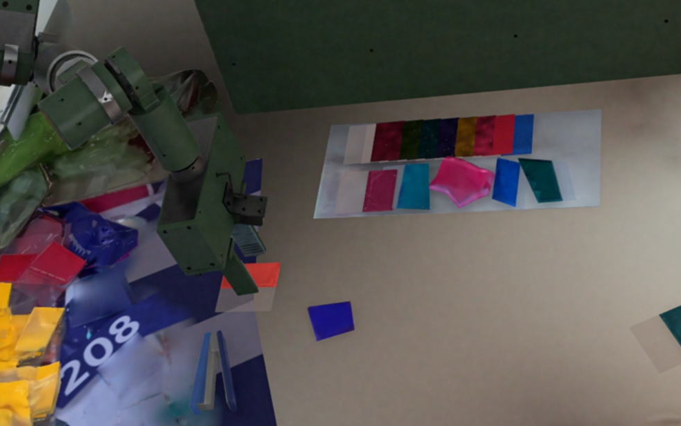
**Give me the range from the camera to the blue stapler at column 211, row 352. Answer in feet.**
From the viewpoint of this photo, the blue stapler at column 211, row 352 is 4.9 feet away.

**how far apart the blue stapler at column 211, row 352 and the yellow packet at column 37, row 330
Answer in feet.**
Between the blue stapler at column 211, row 352 and the yellow packet at column 37, row 330, the distance is 0.7 feet.

**Could you tell me how far apart the surface at column 166, row 340 and the surface at column 239, row 221 really are, in feet?**
The 3D distance between the surface at column 166, row 340 and the surface at column 239, row 221 comes to 0.5 feet.

**Find the real distance, not the image one, between the surface at column 155, row 314 and the surface at column 353, row 68. Answer in feet.**
The Euclidean distance from the surface at column 155, row 314 to the surface at column 353, row 68 measures 1.1 feet.

**Estimate how far the surface at column 17, row 12 lies from the surface at column 92, row 213 in the physical scene. Answer in feet.**
Between the surface at column 92, row 213 and the surface at column 17, row 12, the distance is 0.8 feet.

**depth of the yellow packet at column 37, row 330
Answer in feet.**
From where the picture was taken, the yellow packet at column 37, row 330 is about 5.1 feet away.

**Tell me if the surface at column 92, row 213 is beyond 10 feet from the camera. Reply YES or NO.**
NO

